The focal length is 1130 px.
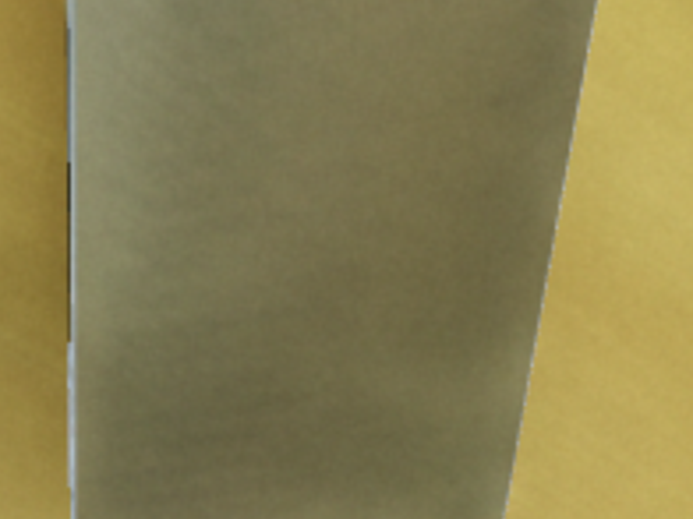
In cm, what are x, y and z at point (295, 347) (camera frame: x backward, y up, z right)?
(-10.6, -0.8, -0.5)

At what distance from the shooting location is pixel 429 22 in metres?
0.095

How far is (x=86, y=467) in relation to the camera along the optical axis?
0.110 m

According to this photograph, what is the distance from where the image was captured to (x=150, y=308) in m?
0.103

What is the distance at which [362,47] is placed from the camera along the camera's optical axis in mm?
95

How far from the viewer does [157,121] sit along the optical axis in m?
0.096

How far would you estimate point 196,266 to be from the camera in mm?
102

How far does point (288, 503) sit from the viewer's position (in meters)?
0.113

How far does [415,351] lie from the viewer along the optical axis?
10.8 cm

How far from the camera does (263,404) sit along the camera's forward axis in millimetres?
108

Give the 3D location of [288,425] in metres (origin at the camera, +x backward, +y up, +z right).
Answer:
(-0.110, -0.016, -0.006)

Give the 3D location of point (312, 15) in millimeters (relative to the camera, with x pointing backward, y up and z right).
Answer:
(-93, 20, -3)
